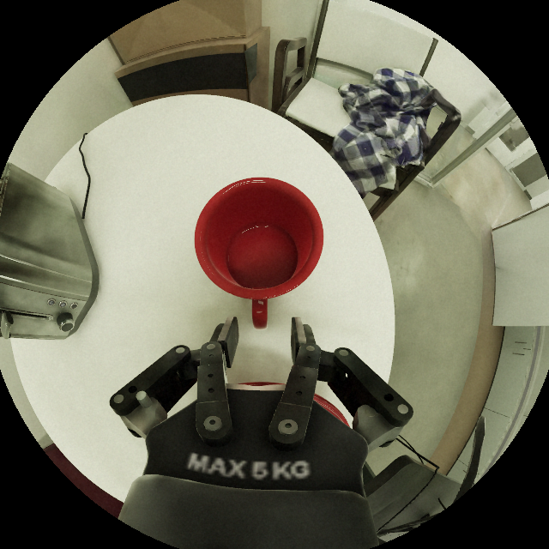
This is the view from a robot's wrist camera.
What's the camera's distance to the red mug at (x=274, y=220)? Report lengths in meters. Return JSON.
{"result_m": 0.201}
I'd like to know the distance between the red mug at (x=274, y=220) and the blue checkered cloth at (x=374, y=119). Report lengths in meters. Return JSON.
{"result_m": 0.555}
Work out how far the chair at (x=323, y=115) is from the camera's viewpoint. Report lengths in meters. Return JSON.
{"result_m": 0.451}
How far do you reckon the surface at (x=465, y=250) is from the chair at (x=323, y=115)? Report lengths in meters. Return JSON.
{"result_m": 1.461}
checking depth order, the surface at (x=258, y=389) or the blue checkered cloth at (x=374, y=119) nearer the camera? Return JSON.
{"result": "surface at (x=258, y=389)"}
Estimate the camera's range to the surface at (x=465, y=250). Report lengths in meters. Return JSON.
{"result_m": 1.027}
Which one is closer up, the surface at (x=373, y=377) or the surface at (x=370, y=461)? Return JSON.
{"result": "surface at (x=373, y=377)"}
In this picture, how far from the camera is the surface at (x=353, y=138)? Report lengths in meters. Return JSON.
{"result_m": 0.431}
